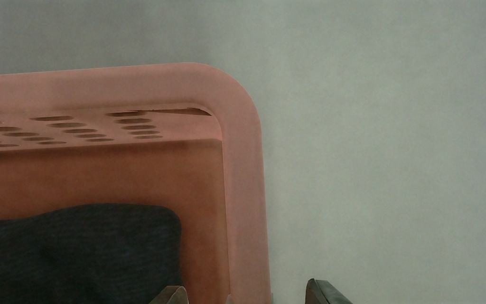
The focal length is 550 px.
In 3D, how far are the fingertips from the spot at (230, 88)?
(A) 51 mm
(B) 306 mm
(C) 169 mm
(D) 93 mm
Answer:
(A)
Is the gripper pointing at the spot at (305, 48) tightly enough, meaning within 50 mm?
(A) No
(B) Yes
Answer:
(B)
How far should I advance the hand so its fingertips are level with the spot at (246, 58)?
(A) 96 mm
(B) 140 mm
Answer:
(A)
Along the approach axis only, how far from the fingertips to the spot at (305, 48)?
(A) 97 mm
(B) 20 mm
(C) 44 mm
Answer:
(A)
